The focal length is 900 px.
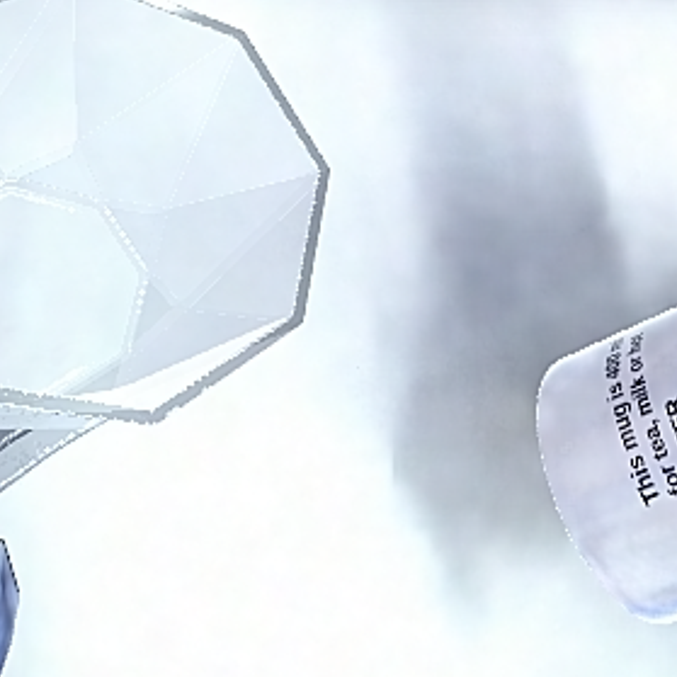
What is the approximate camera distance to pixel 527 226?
32.9 centimetres

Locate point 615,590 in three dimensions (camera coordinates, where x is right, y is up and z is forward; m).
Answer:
(0.076, -0.068, 0.246)

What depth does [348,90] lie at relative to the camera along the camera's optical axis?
0.999 feet

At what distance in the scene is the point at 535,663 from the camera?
307 millimetres

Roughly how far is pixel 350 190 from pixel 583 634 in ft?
0.566

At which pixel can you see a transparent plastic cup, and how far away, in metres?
(141, 229), 0.258 metres

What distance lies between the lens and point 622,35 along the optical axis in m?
0.365

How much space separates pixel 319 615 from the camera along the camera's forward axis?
279 mm

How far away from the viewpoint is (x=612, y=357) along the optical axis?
0.825ft

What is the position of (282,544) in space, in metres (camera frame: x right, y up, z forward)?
(-0.013, -0.058, 0.277)

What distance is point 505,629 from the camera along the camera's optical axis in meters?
0.304

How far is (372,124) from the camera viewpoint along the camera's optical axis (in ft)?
1.007
